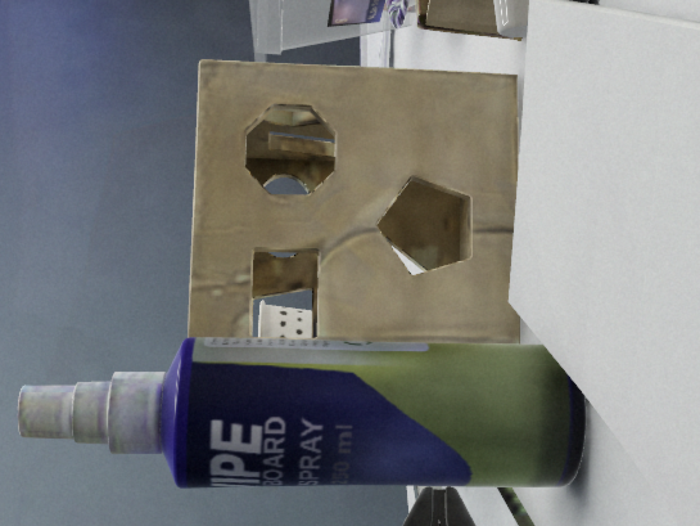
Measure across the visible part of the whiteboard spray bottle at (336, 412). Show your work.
Physical size ≈ 13.9 cm
Edges: (161, 412), (585, 412)
Apparent size = 585 - 161 = 424 px
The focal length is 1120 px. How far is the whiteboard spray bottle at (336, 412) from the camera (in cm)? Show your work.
Depth = focal length · physical size / apparent size = 1120 · 13.9 / 424 = 36.7 cm
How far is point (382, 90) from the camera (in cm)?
49.3
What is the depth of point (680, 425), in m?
0.267
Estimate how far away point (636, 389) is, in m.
0.300
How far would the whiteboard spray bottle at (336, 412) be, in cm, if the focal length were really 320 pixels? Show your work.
Depth = focal length · physical size / apparent size = 320 · 13.9 / 424 = 10.5 cm
